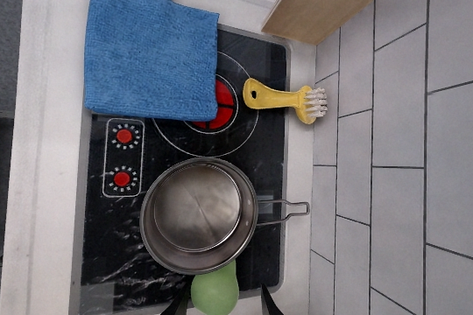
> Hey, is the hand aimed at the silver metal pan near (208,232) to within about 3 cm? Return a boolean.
False
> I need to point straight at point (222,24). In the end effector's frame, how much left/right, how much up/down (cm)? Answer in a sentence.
It's 0.5 cm to the left and 24.9 cm up.
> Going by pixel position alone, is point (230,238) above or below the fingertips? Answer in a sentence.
In the photo, point (230,238) is above the fingertips.
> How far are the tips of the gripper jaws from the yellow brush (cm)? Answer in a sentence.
The fingertips are 18.8 cm from the yellow brush.
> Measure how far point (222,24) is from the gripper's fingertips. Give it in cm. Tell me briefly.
About 25.0 cm straight-line.
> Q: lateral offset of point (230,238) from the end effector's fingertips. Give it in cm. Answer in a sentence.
It's 0.4 cm to the right.
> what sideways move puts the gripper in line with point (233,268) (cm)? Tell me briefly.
Just about 0.7 cm to the right.
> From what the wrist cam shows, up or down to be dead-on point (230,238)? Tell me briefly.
Should be up.
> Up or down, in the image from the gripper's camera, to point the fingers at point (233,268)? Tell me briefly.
Up in the wrist-cam view.
